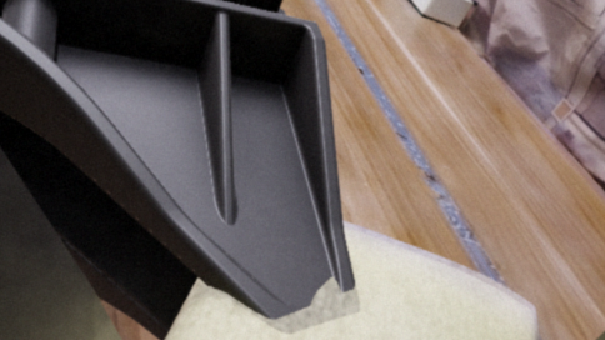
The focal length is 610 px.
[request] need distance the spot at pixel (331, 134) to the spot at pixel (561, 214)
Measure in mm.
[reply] The distance separating the spot at pixel (331, 134) and the spot at pixel (561, 214) is roughly 521 mm.
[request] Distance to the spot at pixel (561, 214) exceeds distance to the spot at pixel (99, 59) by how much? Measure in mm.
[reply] The spot at pixel (561, 214) is farther from the camera than the spot at pixel (99, 59) by 457 mm.
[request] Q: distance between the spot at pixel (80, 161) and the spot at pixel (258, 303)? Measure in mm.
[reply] Straight-line distance, the spot at pixel (80, 161) to the spot at pixel (258, 303): 43 mm.
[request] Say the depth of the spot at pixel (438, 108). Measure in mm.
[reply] The range from the camera to the spot at pixel (438, 108) is 666 mm.
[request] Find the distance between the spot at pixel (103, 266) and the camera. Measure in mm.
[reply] The depth of the spot at pixel (103, 266) is 128 mm.
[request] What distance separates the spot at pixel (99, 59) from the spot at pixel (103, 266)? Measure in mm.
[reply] A string stretched from the spot at pixel (99, 59) to the spot at pixel (103, 266) would measure 45 mm.
